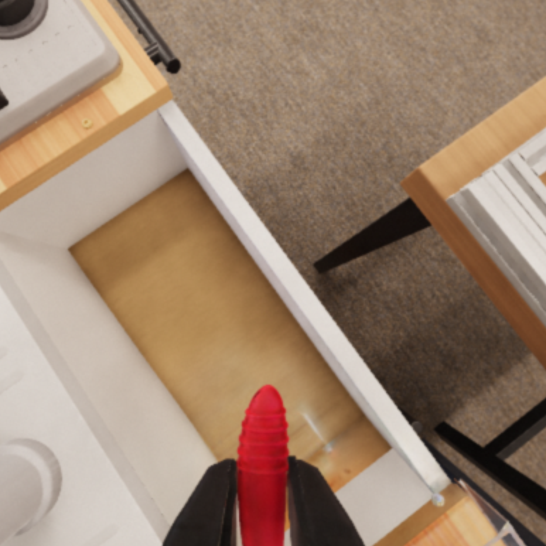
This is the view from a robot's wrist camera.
**Which way should the end effector shift to line up with the knob at (6, 6), left or right? Answer in a sentence.**
It's left for the knob at (6, 6).

**For the gripper to line up with the knob at (6, 6), what vertical move in the end effector's frame is needed? Answer in a sentence.**
Shift 25.4 cm up to line up.

**What's the forward offset of the knob at (6, 6) from the fingertips along the tool axis? Tell me briefly.**
The knob at (6, 6): 2.3 cm.

